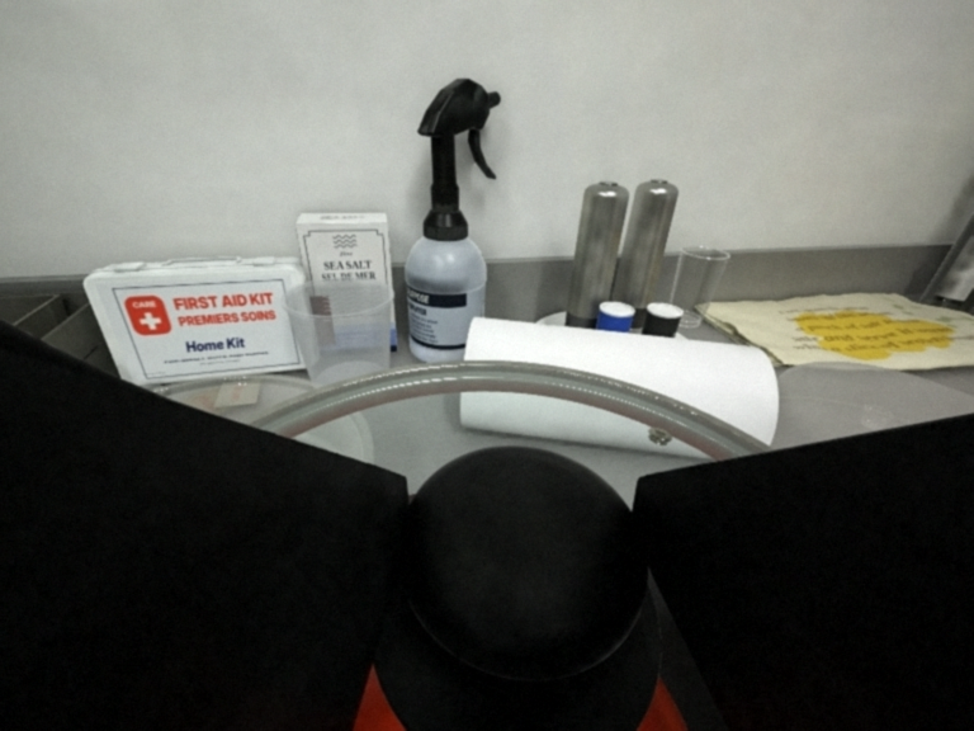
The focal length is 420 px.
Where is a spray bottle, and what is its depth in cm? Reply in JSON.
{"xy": [443, 253], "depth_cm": 47.6}
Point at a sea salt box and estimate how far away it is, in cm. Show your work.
Position in the image: (330, 255)
Edge pixels: (300, 251), (390, 251)
Size in the image = 390 - 300 = 90 px
Physical size: about 9.8 cm
Depth = focal length * physical size / size in the image = 420 * 9.8 / 90 = 45.7 cm
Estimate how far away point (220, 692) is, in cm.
2.8
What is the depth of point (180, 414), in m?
0.024
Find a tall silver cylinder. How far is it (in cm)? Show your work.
Position in the image: (594, 226)
Edge pixels: (574, 251), (616, 258)
Size in the image = sqrt((616 - 574)^2 + (258 - 251)^2) = 43 px
Physical size: about 4.9 cm
Depth = focal length * physical size / size in the image = 420 * 4.9 / 43 = 47.9 cm
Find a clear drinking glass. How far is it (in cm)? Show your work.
Position in the image: (689, 287)
Edge pixels: (687, 327), (706, 247)
Size in the image = sqrt((706 - 687)^2 + (327 - 247)^2) = 82 px
Physical size: about 12.7 cm
Depth = focal length * physical size / size in the image = 420 * 12.7 / 82 = 65.0 cm
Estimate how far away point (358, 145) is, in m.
0.494
